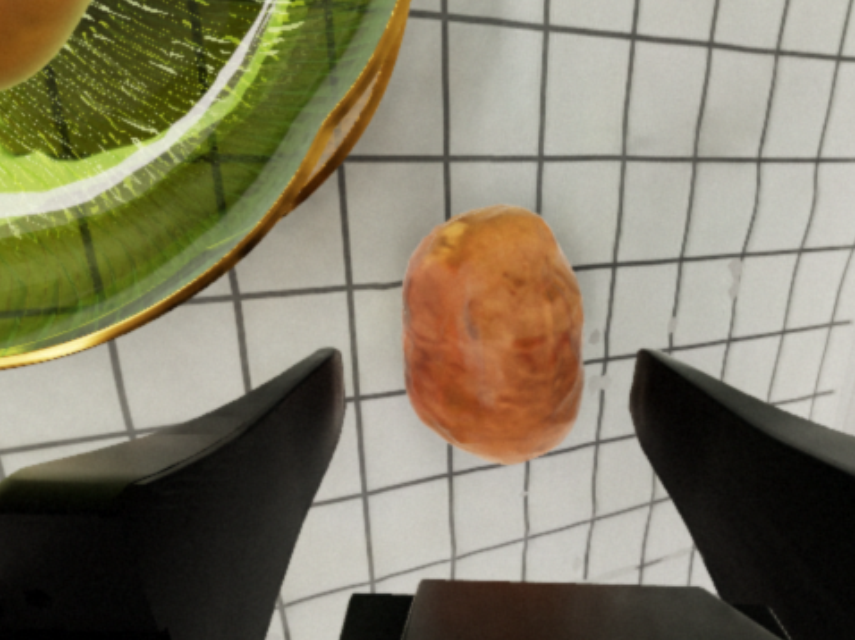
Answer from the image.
In the end effector's frame, what's the up/down move from the current aim to the spot at pixel <741, 56>?
1) 10.2 cm up
2) 10.2 cm down
Answer: 1
fingertips to the spot at pixel <750, 365>, forward component along the tool axis only?
1) 5.1 cm
2) 9.7 cm
Answer: 2
Looking down from my wrist, is the spot at pixel <741, 56> off to my left?
1) Yes
2) No
Answer: 2
